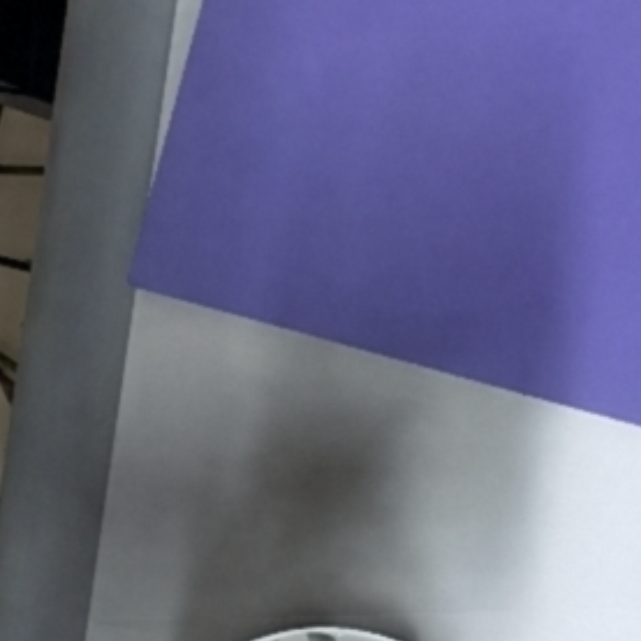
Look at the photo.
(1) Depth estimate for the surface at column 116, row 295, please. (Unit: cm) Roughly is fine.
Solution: ~25 centimeters
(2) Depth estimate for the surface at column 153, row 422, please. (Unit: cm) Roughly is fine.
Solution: ~25 centimeters
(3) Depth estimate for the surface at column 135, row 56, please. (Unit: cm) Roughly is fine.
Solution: ~24 centimeters
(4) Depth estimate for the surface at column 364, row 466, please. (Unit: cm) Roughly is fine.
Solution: ~24 centimeters
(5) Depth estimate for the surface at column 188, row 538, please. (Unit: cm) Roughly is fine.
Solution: ~25 centimeters
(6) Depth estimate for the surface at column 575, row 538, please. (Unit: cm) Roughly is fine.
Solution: ~24 centimeters
